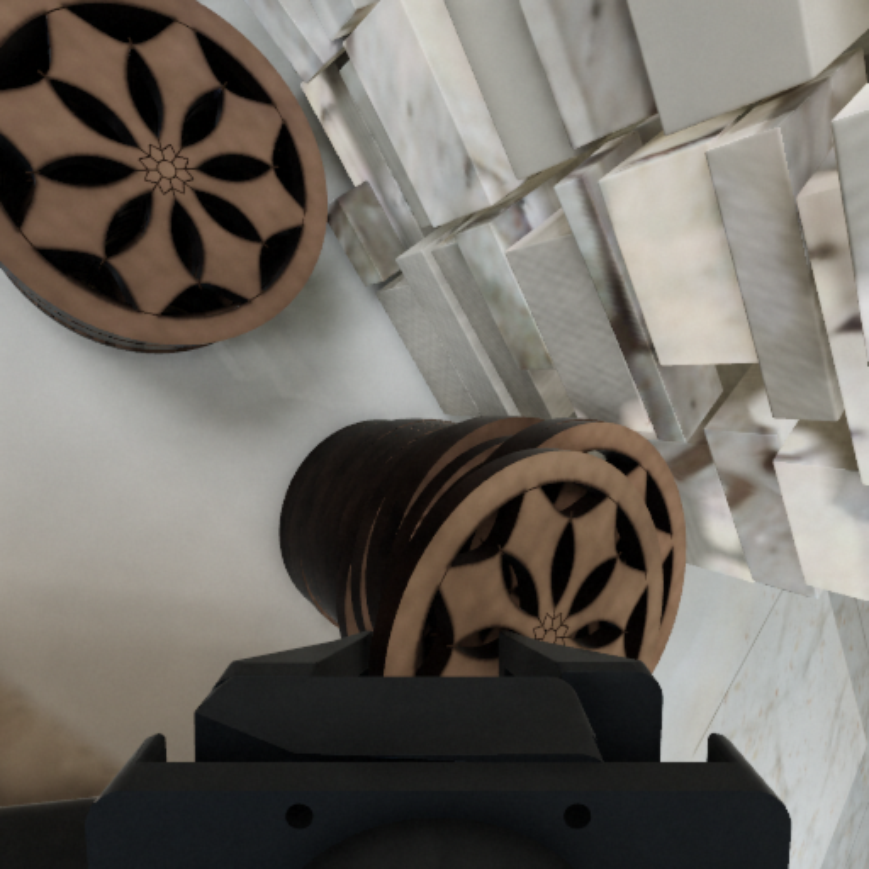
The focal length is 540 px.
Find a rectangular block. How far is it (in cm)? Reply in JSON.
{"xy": [420, 87], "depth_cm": 23.3}
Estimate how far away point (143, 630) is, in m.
0.29
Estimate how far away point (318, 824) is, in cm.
7.8
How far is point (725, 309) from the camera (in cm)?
19.4
